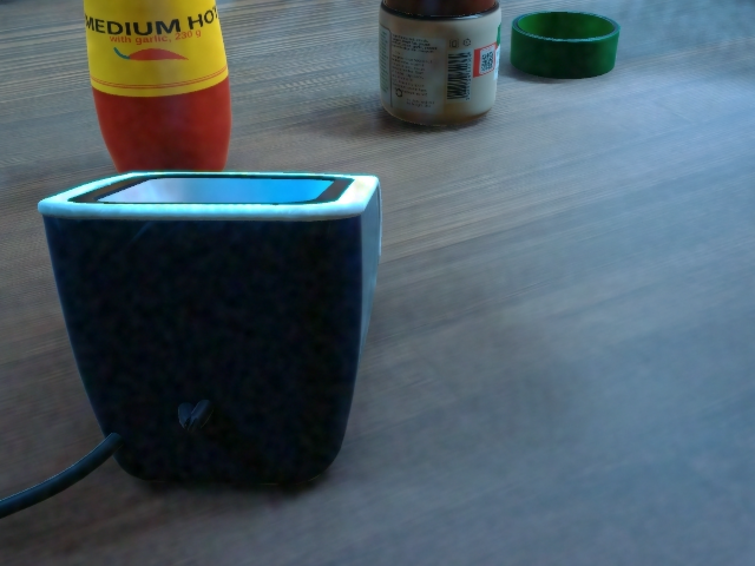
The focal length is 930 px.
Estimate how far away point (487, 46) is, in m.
0.49
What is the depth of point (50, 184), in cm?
45.7
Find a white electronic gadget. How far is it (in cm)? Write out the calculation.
Pixel: (267, 310)
Opposite edges: (66, 328), (367, 328)
Size in pixels = 367 − 66 = 301 px
Physical size ≈ 8.3 cm
Depth = focal length × physical size ÷ size in pixels = 930 × 8.3 ÷ 301 = 25.6 cm
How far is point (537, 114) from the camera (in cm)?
52.7
